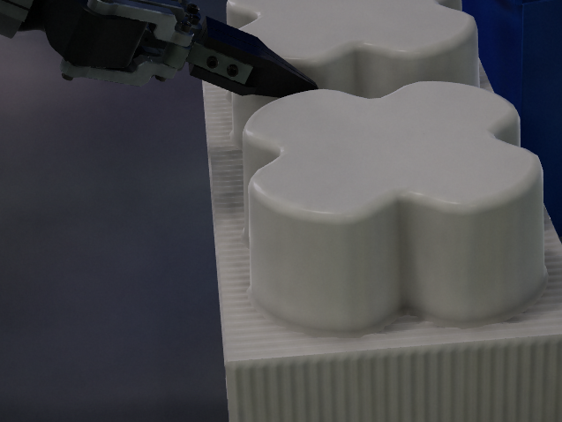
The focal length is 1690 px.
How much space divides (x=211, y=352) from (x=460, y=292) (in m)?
0.299

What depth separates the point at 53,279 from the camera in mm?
1018

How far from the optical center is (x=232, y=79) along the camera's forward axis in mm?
751

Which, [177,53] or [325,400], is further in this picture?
[177,53]

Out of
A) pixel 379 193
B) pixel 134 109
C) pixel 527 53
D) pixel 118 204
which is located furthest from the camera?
pixel 134 109

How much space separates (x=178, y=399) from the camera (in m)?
0.902

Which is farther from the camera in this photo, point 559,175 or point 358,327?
point 559,175

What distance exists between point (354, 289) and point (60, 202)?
47.6 centimetres

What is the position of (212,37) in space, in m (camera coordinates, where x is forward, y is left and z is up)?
(0.741, 0.030, 0.076)

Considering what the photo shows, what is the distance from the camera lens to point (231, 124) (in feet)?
2.773

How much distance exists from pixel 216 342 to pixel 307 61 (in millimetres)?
228

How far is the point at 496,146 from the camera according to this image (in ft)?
2.262

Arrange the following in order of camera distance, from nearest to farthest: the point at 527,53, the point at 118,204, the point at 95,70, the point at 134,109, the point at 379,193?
1. the point at 379,193
2. the point at 95,70
3. the point at 527,53
4. the point at 118,204
5. the point at 134,109

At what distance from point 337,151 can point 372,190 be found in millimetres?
37

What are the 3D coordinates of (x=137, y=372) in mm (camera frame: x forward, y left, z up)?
(927, 79, -88)

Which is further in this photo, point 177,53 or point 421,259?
point 177,53

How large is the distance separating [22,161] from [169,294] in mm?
214

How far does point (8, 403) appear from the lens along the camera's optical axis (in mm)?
907

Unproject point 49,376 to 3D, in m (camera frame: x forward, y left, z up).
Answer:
(0.927, 0.127, -0.091)

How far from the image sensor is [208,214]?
1080 mm

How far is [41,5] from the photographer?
2.330 feet

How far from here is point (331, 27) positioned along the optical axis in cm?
80.7

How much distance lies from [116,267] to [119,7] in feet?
1.140
